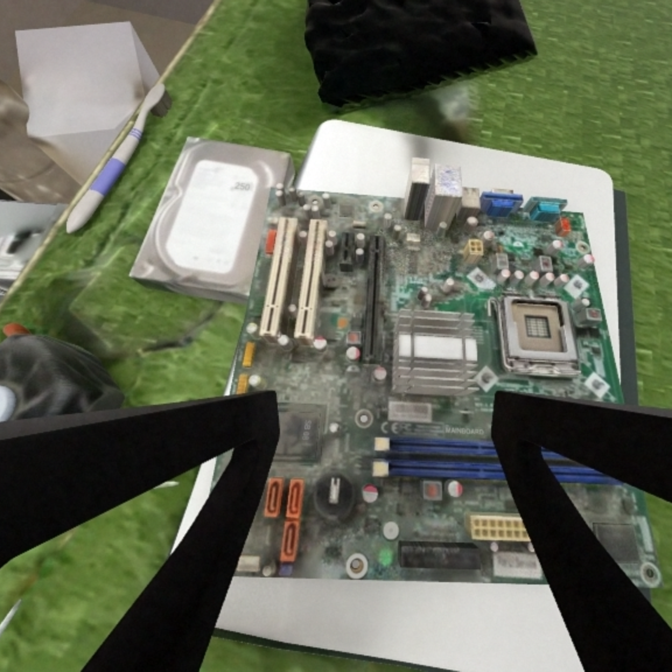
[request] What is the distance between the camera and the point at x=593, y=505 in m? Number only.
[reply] 0.168
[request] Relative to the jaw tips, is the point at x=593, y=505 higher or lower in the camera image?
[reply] lower
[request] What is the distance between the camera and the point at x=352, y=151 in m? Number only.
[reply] 0.245
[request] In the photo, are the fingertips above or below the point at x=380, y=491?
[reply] above
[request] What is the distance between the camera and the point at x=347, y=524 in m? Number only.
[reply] 0.158
